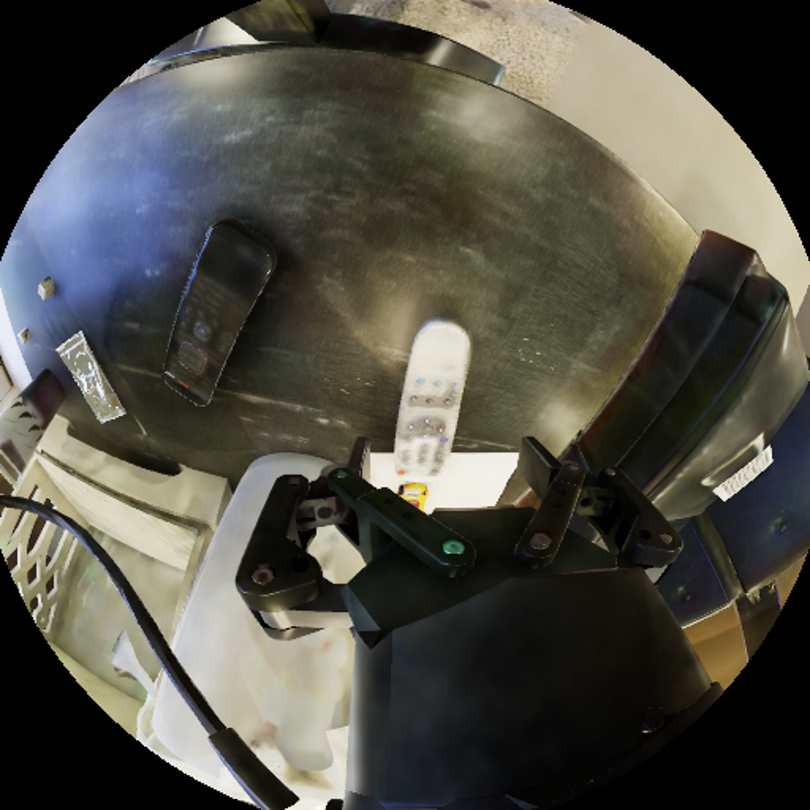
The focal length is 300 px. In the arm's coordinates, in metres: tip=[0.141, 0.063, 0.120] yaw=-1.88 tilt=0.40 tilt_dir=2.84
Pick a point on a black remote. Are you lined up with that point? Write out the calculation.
Black remote: pixel (198, 345)
Going straight down, the gripper lands at: (437, 395)
Gap right in the picture ≈ -0.172 m
Gap up in the picture ≈ 0.043 m
Picture right, in the arm's axes = (cos(yaw), sin(yaw)) = (cos(-1.88), sin(-1.88)) = (-0.304, -0.953)
Picture up, in the arm's axes = (-sin(yaw), cos(yaw)) = (0.953, -0.304)
Move = gap right × picture right + gap up × picture up = -0.172 × (-0.304, -0.953) + 0.043 × (0.953, -0.304) = (0.093, 0.151) m
Target = tip + move = (0.141, 0.063) + (0.093, 0.151) = (0.234, 0.214) m
Distance to move = √(0.093² + 0.151²) = 0.177 m
Lined up (within 0.02 m)? 0.177 ≥ 0.02, so no
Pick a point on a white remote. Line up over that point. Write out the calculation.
White remote: pixel (429, 424)
Going straight down, the gripper lands at: (437, 395)
Gap right in the picture ≈ -0.004 m
Gap up in the picture ≈ -0.028 m
Picture right, in the arm's axes = (cos(yaw), sin(yaw)) = (cos(-1.88), sin(-1.88)) = (-0.304, -0.953)
Picture up, in the arm's axes = (-sin(yaw), cos(yaw)) = (0.953, -0.304)
Move = gap right × picture right + gap up × picture up = -0.004 × (-0.304, -0.953) + (-0.028) × (0.953, -0.304) = (-0.025, 0.012) m
Target = tip + move = (0.141, 0.063) + (-0.025, 0.012) = (0.116, 0.075) m
Distance to move = √((-0.025)² + 0.012²) = 0.028 m
Lined up before moving (within 0.02 m)? 0.028 ≥ 0.02, so no
